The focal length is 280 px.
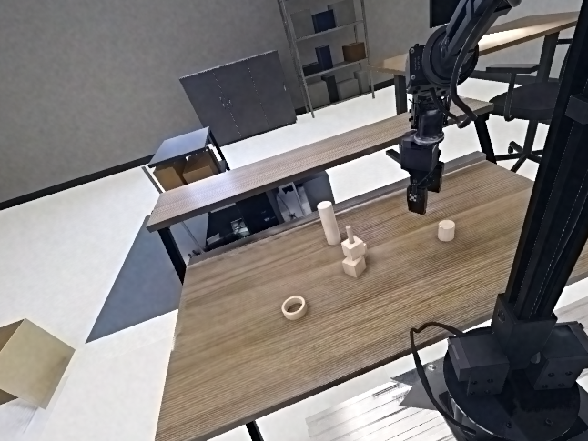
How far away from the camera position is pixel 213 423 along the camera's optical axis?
1.152 feet

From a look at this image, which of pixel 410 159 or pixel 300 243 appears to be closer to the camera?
pixel 410 159

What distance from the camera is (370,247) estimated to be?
54.5 cm

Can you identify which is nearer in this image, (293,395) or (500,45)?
(293,395)

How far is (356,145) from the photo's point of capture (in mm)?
650

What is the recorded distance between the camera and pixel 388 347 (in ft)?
1.16

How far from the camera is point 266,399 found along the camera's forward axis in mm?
352

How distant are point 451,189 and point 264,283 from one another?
1.575 feet

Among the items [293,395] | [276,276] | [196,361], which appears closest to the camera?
[293,395]

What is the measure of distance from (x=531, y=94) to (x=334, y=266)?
76.65 inches

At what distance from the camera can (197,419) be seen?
364 millimetres

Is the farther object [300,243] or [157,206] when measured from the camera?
[157,206]

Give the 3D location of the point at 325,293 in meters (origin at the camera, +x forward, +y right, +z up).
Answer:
(0.481, 0.058, -0.138)

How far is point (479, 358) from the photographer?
176mm

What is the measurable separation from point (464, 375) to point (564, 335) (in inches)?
3.16

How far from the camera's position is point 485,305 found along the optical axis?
0.35 metres

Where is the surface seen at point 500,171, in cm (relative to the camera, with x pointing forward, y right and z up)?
(62.9, 50.1, 11.2)

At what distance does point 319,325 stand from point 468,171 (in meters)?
0.55

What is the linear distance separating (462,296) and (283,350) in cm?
28.9

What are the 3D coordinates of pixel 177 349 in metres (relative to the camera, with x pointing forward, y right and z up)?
(0.484, -0.193, -0.229)

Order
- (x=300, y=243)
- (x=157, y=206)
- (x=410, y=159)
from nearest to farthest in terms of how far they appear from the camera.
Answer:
(x=410, y=159) < (x=300, y=243) < (x=157, y=206)

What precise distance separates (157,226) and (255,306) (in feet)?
0.85

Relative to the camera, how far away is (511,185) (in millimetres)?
569
